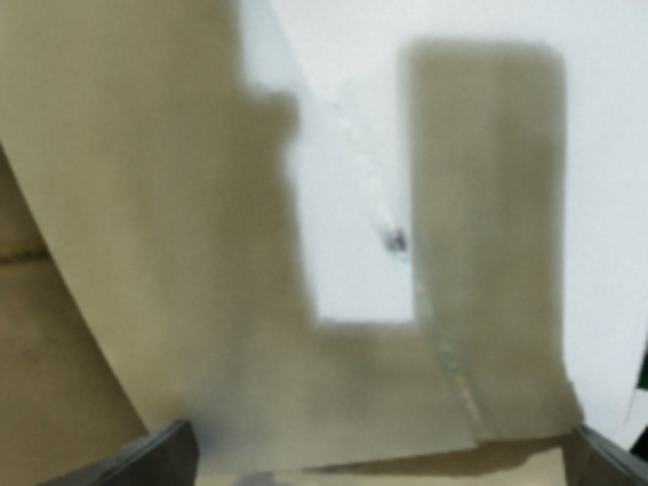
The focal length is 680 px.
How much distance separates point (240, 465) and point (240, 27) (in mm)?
101

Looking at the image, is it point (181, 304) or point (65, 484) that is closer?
point (65, 484)

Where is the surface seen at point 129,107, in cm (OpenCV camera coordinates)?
(-3.3, -2.2, 10.9)

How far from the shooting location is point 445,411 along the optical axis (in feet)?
0.45

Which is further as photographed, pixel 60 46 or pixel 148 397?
pixel 148 397

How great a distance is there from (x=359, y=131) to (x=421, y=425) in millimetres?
67

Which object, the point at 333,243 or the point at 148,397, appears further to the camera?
the point at 148,397

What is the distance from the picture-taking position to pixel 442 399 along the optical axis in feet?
0.44

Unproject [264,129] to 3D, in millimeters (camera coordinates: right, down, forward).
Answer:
(-10, -18, 108)

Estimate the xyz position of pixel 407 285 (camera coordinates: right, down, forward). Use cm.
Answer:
(1.5, 0.8, 12.1)

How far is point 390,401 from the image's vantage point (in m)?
0.14

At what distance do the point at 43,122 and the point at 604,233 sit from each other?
3.92 inches

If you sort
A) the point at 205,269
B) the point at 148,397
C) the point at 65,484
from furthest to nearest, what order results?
the point at 148,397 > the point at 205,269 > the point at 65,484

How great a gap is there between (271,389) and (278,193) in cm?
4.6

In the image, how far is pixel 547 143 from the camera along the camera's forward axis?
103 mm

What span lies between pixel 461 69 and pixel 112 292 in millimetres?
78

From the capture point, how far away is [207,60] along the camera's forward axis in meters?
0.10

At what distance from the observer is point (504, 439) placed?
0.458 ft

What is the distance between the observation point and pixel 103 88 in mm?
108

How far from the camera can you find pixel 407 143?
0.11 m

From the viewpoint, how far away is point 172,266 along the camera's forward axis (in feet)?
0.41

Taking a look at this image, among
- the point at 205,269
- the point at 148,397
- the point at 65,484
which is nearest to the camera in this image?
the point at 65,484
